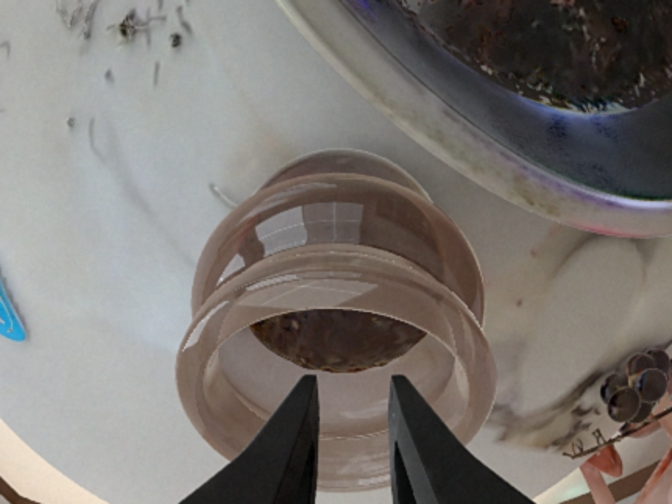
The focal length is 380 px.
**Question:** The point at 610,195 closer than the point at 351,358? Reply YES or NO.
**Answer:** YES.

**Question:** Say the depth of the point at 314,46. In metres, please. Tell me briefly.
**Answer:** The point at 314,46 sits about 0.079 m away.

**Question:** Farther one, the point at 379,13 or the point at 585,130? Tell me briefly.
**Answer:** The point at 585,130, by depth.

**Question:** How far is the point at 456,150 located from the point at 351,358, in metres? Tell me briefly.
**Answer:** About 0.080 m apart.

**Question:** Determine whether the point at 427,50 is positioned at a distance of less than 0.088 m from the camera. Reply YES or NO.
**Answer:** NO.

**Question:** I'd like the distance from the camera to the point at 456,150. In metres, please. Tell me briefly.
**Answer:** Approximately 0.087 m.

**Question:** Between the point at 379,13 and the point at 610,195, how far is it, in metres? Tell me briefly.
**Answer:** Around 0.092 m, point to point.

